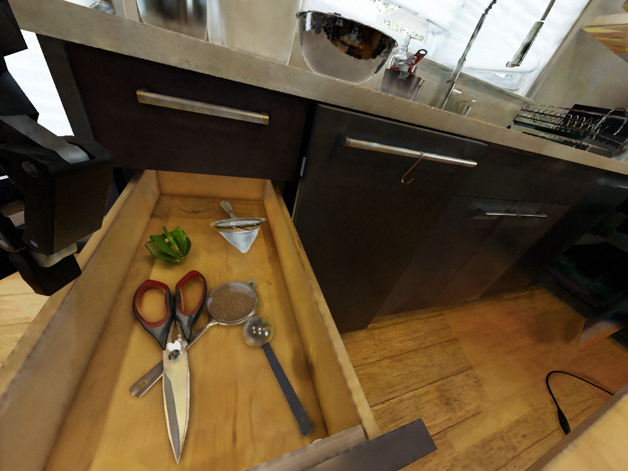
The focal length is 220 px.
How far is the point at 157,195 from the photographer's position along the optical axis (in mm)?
501

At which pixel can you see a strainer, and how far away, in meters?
(237, 305), 0.315 meters

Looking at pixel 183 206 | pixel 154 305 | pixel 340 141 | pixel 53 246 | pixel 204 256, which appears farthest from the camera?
pixel 183 206

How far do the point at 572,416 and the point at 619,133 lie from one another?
4.297ft

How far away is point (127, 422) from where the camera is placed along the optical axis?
21.1cm

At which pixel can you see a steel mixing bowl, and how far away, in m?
(325, 51), 0.377 m

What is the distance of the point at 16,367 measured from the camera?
0.160m

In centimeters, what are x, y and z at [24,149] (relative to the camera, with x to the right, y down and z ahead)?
(-10.9, -3.2, 8.3)

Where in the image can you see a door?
(511, 230)

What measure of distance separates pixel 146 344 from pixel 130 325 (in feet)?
0.119

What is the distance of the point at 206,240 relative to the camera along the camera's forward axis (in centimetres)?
43.5

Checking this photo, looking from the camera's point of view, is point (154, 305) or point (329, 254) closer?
point (154, 305)

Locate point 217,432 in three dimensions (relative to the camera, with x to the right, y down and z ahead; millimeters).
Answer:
(-97, 197, 221)

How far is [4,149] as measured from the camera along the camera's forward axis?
8.1 centimetres

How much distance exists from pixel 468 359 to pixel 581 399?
52.7 cm

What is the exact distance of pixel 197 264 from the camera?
382mm

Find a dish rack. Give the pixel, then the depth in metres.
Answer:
(615,135), 1.055 metres

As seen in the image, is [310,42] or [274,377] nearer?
[274,377]

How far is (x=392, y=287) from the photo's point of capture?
2.572 ft

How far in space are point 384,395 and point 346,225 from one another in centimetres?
74.0

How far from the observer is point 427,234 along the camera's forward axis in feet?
2.120
